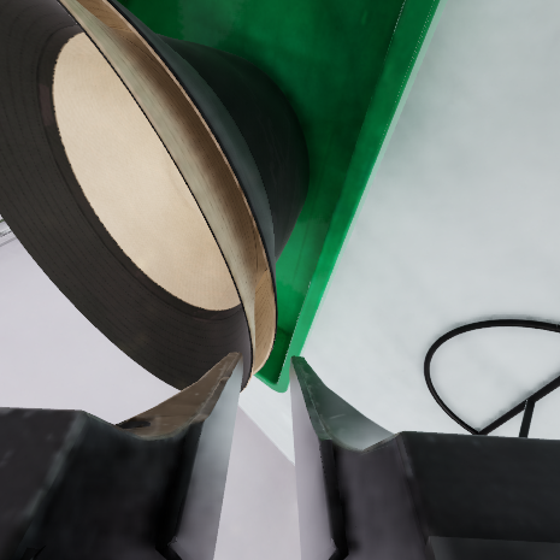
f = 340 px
1. depth of the black wire hat stand near x=517, y=323
No need to be exact.
about 22 cm
2. Work out how far the spot at pixel x=158, y=200 is from the camera's viewpoint. No need to be exact.
about 30 cm
3. Is the spot at pixel x=115, y=219 nearer the camera than the spot at pixel x=27, y=149, or is it the reverse?
the spot at pixel x=27, y=149
